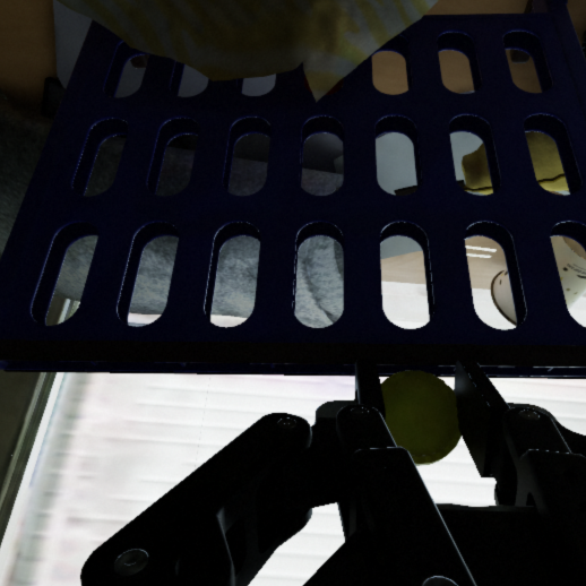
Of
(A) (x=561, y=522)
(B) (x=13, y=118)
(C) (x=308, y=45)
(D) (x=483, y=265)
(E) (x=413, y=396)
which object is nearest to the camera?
(A) (x=561, y=522)

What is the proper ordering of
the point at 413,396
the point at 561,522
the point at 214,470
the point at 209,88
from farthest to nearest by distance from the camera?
the point at 209,88, the point at 413,396, the point at 214,470, the point at 561,522

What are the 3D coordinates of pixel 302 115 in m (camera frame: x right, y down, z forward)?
(0.005, -0.085, 0.225)

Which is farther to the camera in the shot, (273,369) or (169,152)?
(169,152)

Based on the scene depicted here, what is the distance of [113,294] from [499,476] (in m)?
0.15

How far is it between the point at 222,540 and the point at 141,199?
0.16 metres

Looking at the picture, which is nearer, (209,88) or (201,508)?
(201,508)

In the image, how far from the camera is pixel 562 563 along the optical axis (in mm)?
69

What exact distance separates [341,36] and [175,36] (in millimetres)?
77

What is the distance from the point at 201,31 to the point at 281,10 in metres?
0.04

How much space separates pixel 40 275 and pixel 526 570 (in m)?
0.19

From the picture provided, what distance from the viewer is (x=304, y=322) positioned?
19.66 inches

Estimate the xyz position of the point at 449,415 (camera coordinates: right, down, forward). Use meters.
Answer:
(0.054, 0.042, 0.157)

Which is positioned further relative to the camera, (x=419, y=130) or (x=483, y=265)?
(x=483, y=265)

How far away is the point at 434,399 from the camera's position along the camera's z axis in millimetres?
160

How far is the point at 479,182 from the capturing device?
335 millimetres

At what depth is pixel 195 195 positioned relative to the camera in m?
0.21

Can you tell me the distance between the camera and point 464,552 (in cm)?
7.6

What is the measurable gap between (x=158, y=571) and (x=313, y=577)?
0.96 inches

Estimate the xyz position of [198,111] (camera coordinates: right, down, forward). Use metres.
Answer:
(-0.046, -0.088, 0.231)

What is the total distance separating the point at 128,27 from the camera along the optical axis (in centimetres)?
22.9

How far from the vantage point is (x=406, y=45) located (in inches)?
10.21

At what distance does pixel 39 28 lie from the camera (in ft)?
1.08
